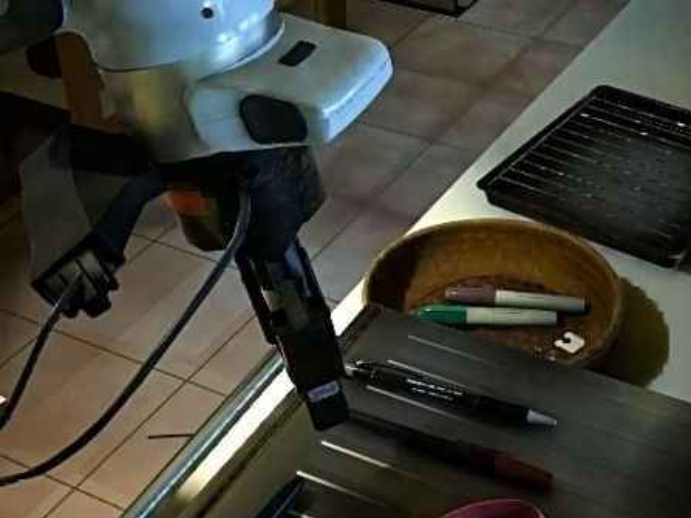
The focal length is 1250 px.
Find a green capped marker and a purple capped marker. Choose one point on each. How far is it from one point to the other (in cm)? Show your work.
Green capped marker: pixel (544, 317), depth: about 122.2 cm
Purple capped marker: pixel (569, 303), depth: about 122.9 cm
Difference in the image plane: about 2.8 cm
Depth difference = 122.9 - 122.2 = 0.7 cm
Total distance = sqrt(difference in the image plane^2 + depth difference^2) = sqrt(2.8^2 + 0.7^2) = 2.9 cm
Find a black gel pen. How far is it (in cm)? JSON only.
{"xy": [450, 395], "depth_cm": 77.1}
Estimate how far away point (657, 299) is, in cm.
127.6
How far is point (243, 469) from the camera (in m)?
0.740
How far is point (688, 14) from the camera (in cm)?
180.8
